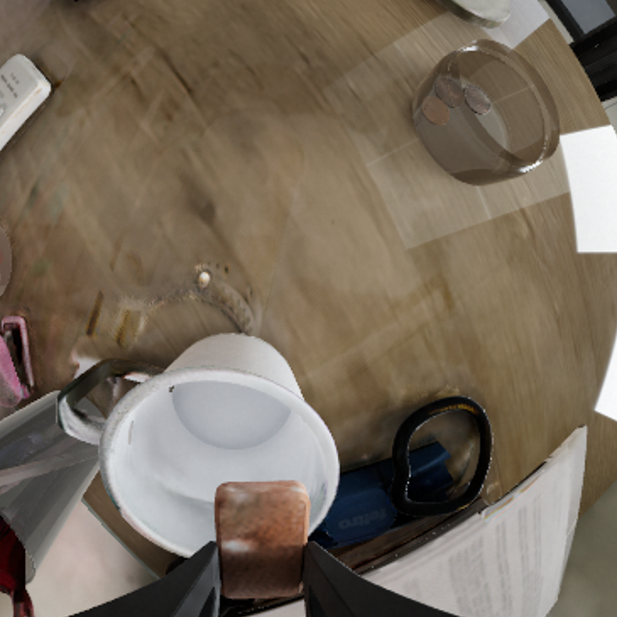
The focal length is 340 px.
Input: Work out how the tool tip must move in its own frame to touch the clear coin jar near (519, 147). Measure in cm.
Output: right: 18.2 / up: 19.1 / forward: 8.7
Input: Please estimate the fingertips' distance from the white mug near (213, 387). Measure in cm.
Output: 11.6
